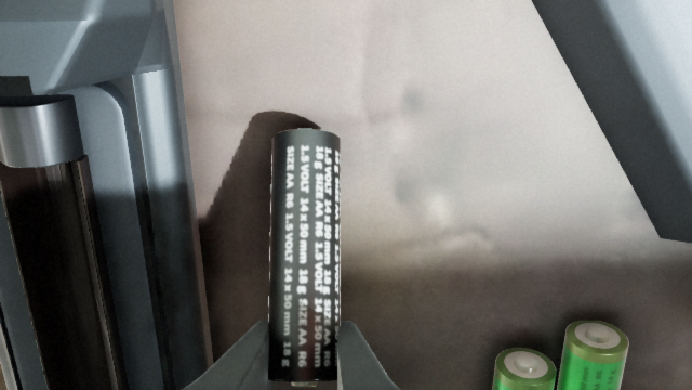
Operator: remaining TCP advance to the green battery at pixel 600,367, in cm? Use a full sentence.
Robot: In the gripper's forward direction, the gap from the tips to the green battery at pixel 600,367 measures 0.9 cm.
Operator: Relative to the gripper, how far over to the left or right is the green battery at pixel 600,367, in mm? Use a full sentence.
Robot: Taken left-right from the claw, the green battery at pixel 600,367 is located 67 mm right.
